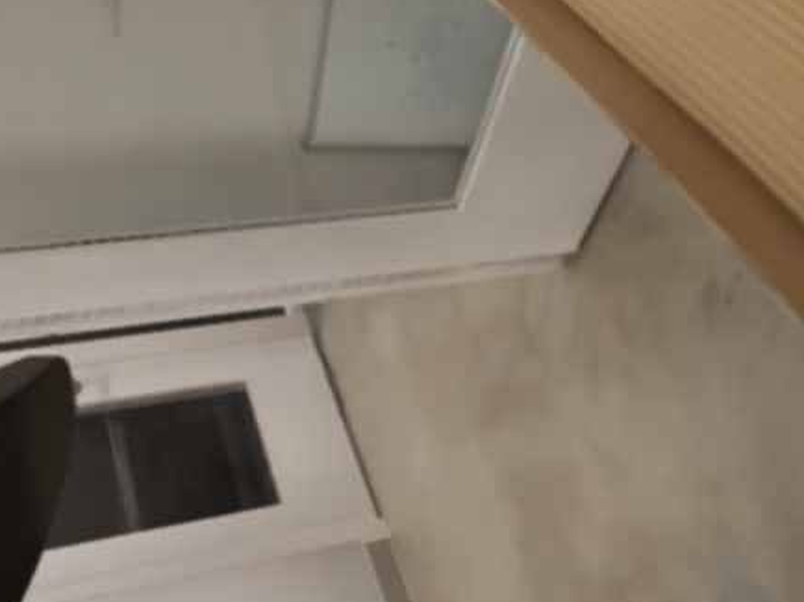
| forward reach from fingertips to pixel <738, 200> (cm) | 10.5 |
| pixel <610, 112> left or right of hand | right |
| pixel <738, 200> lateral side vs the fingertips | right |
